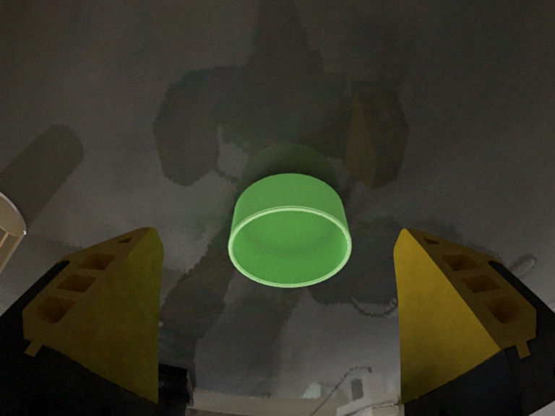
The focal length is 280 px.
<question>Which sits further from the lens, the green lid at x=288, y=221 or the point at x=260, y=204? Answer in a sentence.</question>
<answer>Of the point at x=260, y=204 and the green lid at x=288, y=221, the one sitting further away is the green lid at x=288, y=221.</answer>
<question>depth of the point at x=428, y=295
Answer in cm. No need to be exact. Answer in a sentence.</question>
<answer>The point at x=428, y=295 sits 7 cm from the camera.</answer>
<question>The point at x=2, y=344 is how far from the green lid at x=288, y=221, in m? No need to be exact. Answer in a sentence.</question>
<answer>The straight-line distance between the green lid at x=288, y=221 and the point at x=2, y=344 is 0.11 m.</answer>
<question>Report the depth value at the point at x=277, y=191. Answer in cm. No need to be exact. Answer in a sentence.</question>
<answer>In camera coordinates, the point at x=277, y=191 has a depth of 10 cm.</answer>
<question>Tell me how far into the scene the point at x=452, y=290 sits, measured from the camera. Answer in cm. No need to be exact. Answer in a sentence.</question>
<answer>From where the picture was taken, the point at x=452, y=290 is about 6 cm away.</answer>
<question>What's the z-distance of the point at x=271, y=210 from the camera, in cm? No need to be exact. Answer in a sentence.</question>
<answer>The point at x=271, y=210 sits 9 cm from the camera.</answer>
